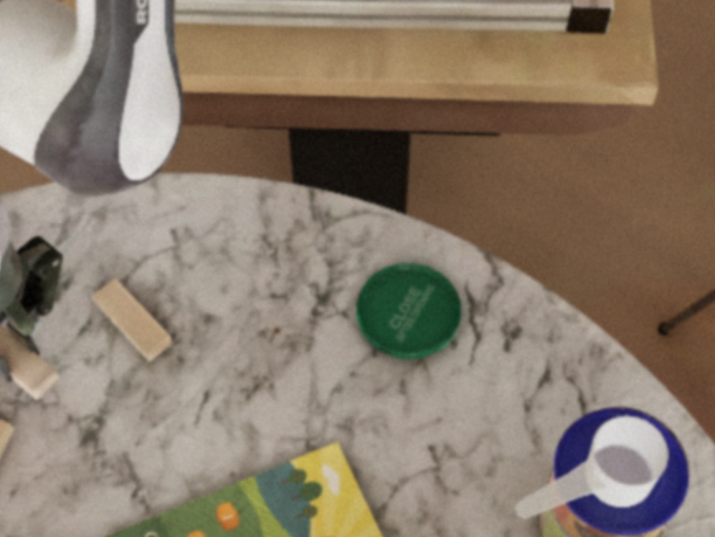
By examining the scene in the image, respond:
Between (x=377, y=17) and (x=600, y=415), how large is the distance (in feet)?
1.733

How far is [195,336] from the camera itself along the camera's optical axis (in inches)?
39.01

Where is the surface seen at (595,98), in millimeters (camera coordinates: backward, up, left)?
(-1171, 164, -229)

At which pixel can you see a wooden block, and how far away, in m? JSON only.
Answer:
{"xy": [147, 346], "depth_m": 0.969}

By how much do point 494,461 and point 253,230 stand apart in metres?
0.290

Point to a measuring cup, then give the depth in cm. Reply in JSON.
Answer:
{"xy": [606, 470], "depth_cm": 79.9}

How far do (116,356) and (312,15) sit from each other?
0.414 meters

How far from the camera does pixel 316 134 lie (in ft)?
4.209

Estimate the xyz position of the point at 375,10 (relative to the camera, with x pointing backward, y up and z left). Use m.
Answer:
(-1.174, 0.252, -0.018)

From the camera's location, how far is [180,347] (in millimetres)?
985

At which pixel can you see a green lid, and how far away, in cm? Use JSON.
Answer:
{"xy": [405, 303], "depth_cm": 100.1}

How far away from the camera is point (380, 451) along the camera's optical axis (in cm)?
94.0

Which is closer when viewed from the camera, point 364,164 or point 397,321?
point 397,321

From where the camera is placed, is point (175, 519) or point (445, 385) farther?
point (445, 385)

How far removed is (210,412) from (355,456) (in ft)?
0.402

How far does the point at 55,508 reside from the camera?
916mm

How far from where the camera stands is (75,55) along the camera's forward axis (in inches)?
25.84

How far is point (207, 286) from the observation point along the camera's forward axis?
1015 mm

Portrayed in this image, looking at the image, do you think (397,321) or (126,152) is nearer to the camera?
(126,152)

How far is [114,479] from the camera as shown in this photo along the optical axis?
36.52 inches
